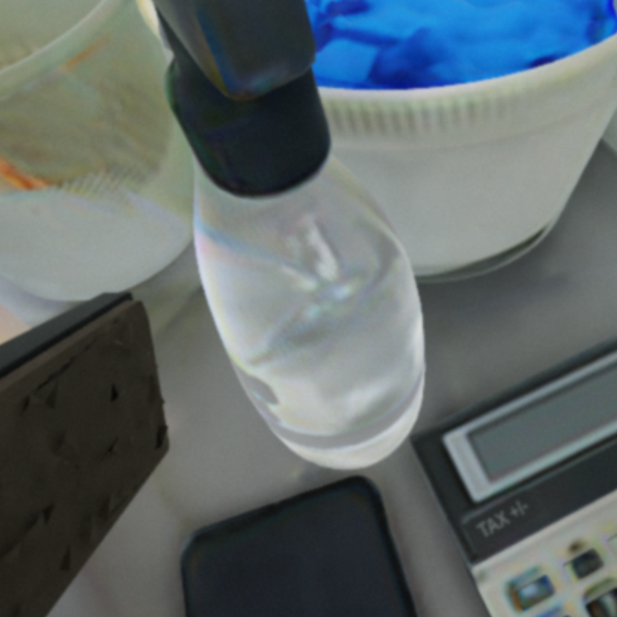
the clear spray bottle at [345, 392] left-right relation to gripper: left
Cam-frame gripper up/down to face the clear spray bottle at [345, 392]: down
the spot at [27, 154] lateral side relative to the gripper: left
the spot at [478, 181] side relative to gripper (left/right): right
